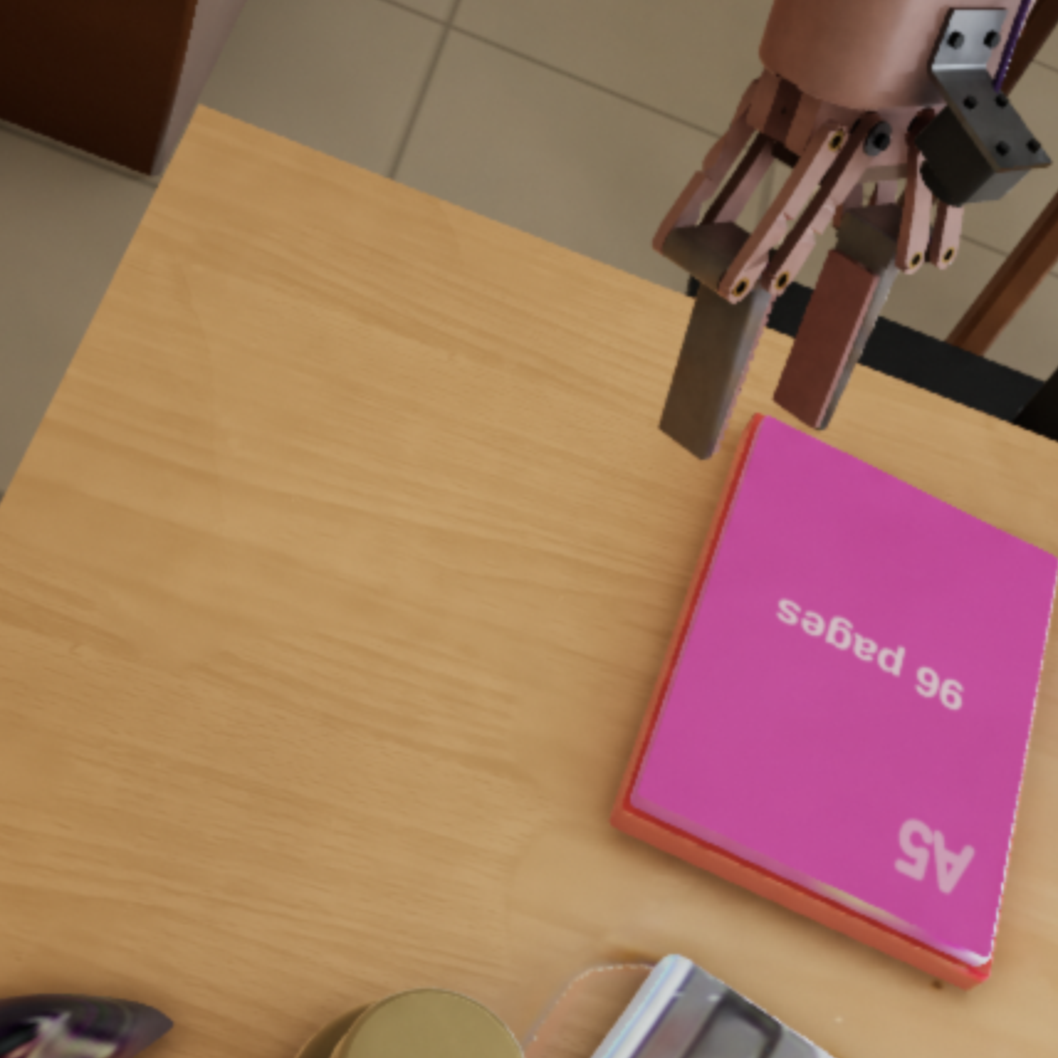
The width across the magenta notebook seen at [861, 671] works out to 147 mm.
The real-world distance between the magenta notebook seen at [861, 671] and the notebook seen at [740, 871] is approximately 104 mm.
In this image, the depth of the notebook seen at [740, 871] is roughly 664 mm.
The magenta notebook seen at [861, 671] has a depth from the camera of 722 mm.
